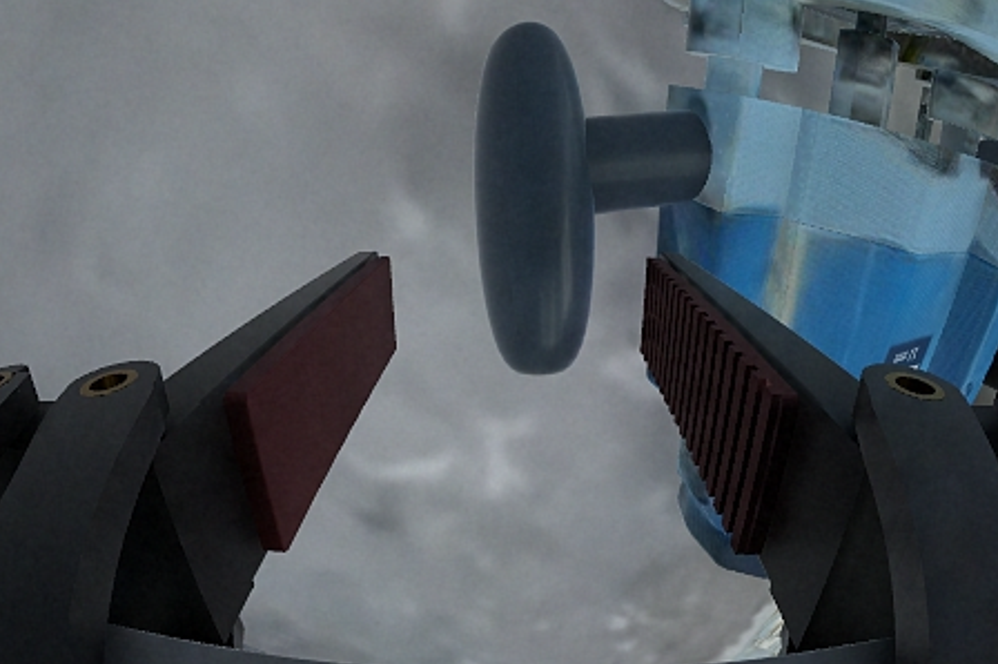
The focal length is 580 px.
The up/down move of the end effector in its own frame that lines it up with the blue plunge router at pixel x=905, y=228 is 1.8 cm up.
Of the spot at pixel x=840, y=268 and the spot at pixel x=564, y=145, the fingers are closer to the spot at pixel x=564, y=145.
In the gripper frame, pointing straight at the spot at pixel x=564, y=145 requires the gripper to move up.
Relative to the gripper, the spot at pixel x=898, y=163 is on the right.
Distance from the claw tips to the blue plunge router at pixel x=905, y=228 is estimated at 12.2 cm.
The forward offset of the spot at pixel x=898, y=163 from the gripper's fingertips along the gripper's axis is 3.2 cm.
